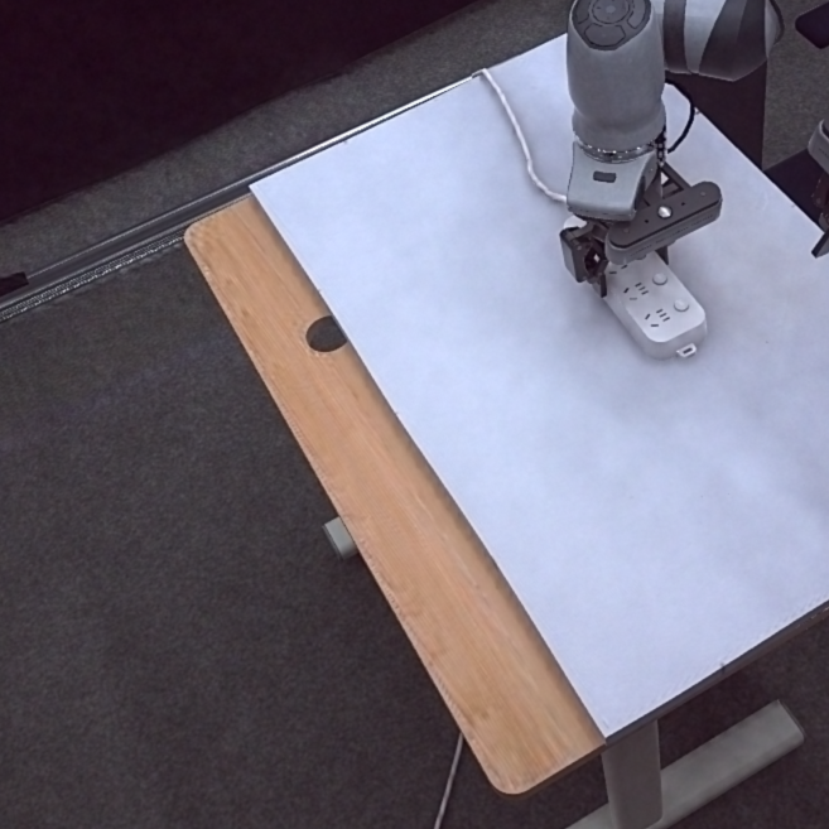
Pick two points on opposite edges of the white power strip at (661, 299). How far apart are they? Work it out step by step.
Real size ≈ 7.3 cm
Opposite edges: (626, 327), (682, 284)
Size in the image = √((682 − 626)² + (327 − 284)²) = 71 px
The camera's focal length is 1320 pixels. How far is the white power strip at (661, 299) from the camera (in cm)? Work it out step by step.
Distance = focal length × real size / size in the image = 1320 × 7.3 / 71 = 135.7 cm
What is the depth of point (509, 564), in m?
1.24
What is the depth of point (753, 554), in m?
1.22
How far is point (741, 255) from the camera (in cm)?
143.2
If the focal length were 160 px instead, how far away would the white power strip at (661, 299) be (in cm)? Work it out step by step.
Distance = focal length × real size / size in the image = 160 × 7.3 / 71 = 16.5 cm
